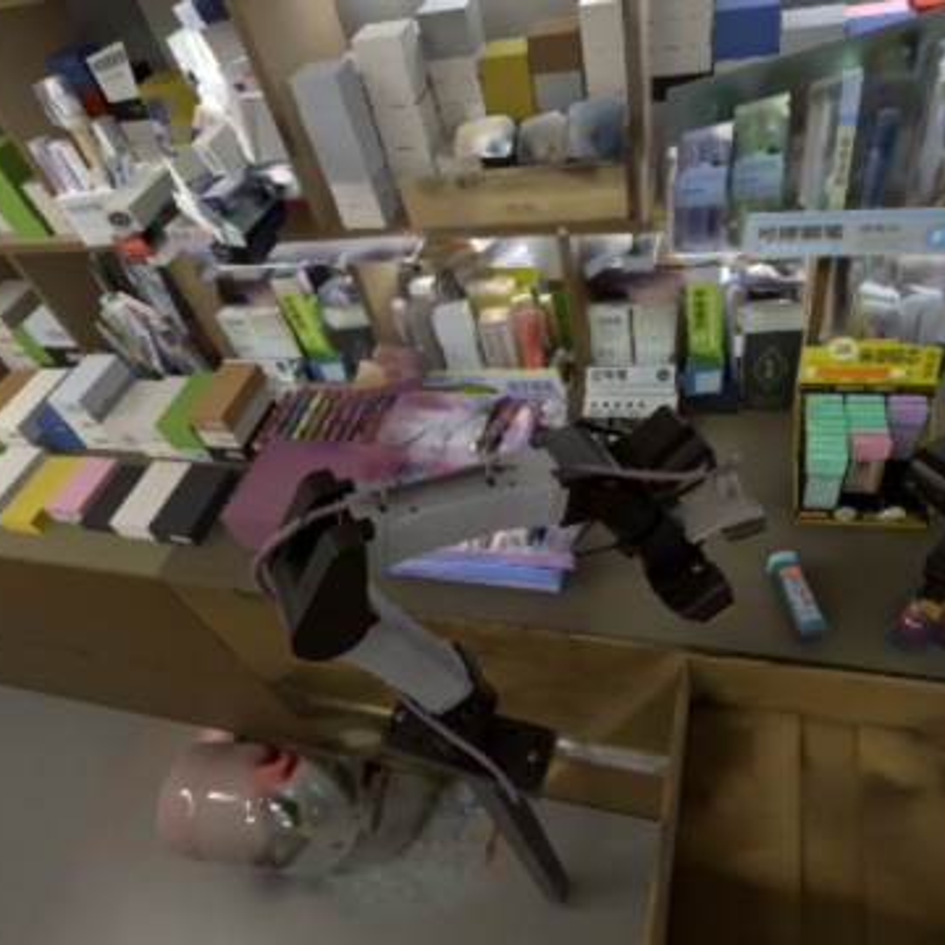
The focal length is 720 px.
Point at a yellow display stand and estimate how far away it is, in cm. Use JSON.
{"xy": [901, 374], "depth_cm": 92.9}
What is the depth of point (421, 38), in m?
0.94
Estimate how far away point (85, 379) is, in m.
1.34
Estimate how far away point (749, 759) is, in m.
0.92
